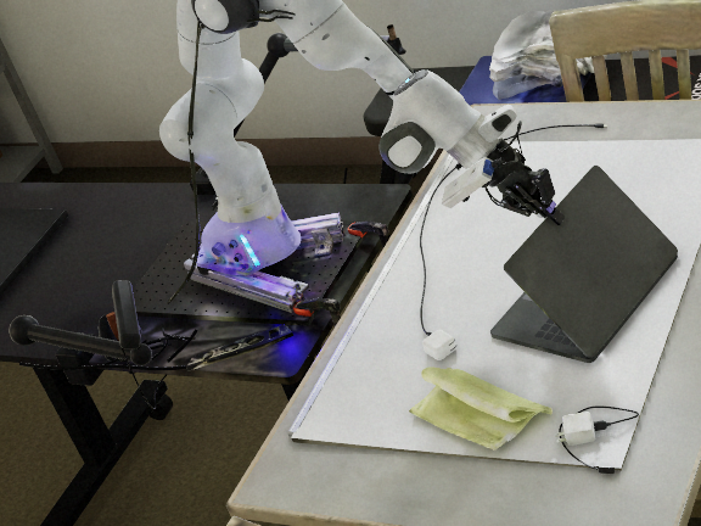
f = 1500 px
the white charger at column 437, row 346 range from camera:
8.6 ft
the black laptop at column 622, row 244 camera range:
8.6 ft
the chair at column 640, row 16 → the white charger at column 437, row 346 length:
3.2 ft
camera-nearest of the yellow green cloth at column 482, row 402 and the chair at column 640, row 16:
The yellow green cloth
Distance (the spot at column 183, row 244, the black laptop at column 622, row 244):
3.4 ft
